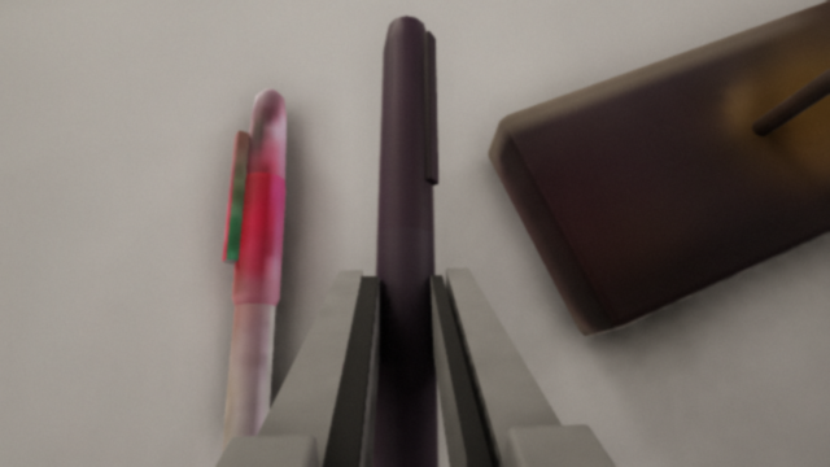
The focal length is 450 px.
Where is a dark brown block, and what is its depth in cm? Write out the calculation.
Pixel: (663, 190)
Opposite edges: (653, 63), (730, 278)
Apparent size = √((730 - 653)² + (278 - 63)²) = 228 px
Physical size ≈ 5.9 cm
Distance = focal length · physical size / apparent size = 450 · 5.9 / 228 = 11.6 cm
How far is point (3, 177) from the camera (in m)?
0.126
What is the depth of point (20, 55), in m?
0.140
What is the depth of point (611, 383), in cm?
11.4
